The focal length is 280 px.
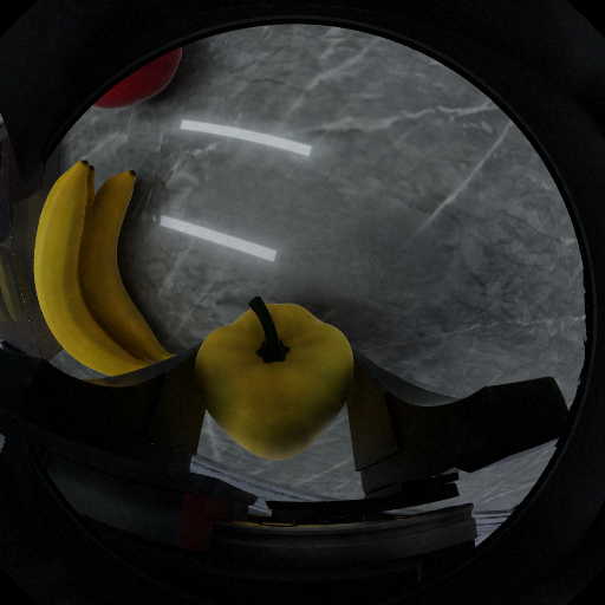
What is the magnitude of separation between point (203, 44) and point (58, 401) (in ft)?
0.692

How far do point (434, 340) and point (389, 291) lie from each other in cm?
5.3

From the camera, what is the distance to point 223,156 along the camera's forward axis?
0.500ft

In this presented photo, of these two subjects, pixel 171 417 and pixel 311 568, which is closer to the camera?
pixel 311 568

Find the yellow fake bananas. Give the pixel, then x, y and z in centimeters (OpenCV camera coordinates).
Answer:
(96,327), at (-14.8, 1.8, 16.0)

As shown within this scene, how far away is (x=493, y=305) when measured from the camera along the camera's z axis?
0.165 m

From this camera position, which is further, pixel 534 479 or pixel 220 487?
pixel 534 479

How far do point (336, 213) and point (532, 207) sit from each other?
138 mm

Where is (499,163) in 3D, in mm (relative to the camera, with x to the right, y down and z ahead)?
(124, -88, 128)

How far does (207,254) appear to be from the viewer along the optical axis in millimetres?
180

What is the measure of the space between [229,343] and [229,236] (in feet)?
0.270

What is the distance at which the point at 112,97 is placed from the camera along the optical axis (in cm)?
10.0

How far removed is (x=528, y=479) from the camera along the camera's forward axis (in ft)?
0.808

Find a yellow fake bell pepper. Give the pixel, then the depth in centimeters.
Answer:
(249, 375), 10.5 centimeters

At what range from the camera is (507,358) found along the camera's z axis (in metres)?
0.179

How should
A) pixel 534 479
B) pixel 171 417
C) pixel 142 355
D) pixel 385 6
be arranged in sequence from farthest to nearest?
pixel 534 479, pixel 142 355, pixel 171 417, pixel 385 6

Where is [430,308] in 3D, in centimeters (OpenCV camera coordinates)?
(8.7, 0.4, 17.4)

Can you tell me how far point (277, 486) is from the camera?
288 millimetres

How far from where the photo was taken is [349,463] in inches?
9.78
